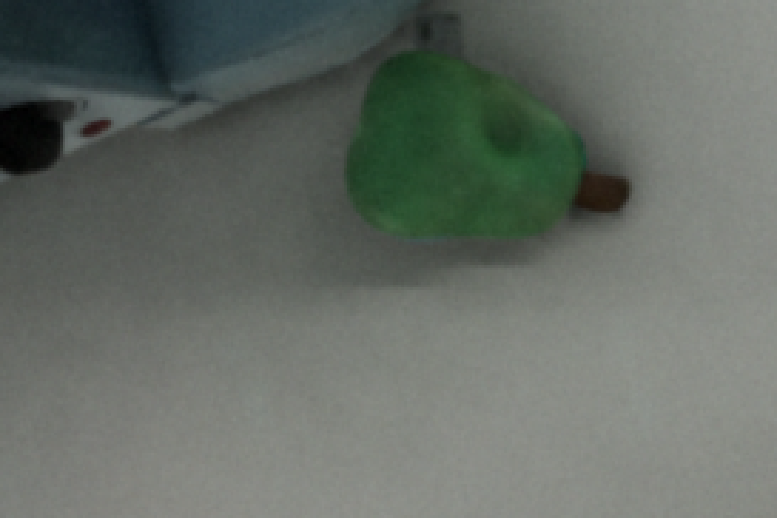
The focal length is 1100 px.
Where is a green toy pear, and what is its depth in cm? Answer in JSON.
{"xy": [414, 126], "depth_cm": 34.7}
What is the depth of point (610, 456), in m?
0.40
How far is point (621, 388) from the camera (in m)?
0.40
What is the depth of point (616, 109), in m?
0.40
